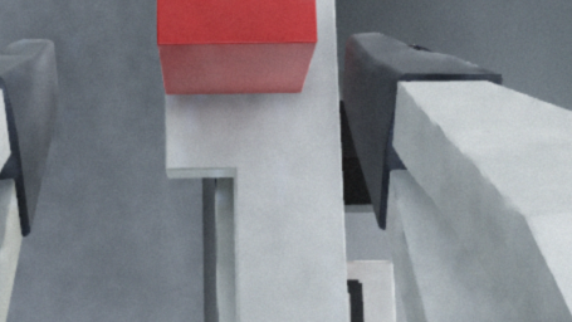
The distance from the fingertips to the point at (571, 3) is 277 mm.
